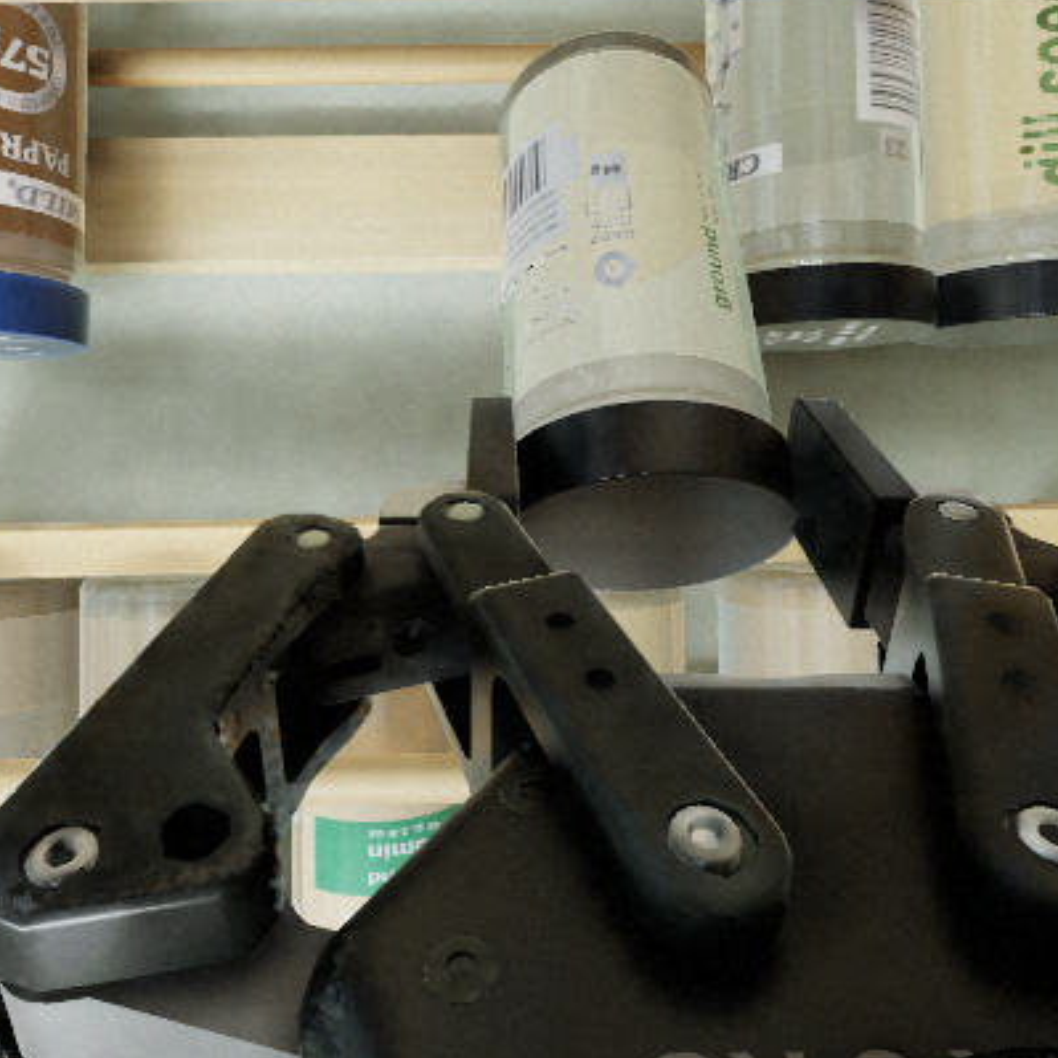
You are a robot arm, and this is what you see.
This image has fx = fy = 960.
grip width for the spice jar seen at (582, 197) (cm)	4.5
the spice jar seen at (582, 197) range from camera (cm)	17.6
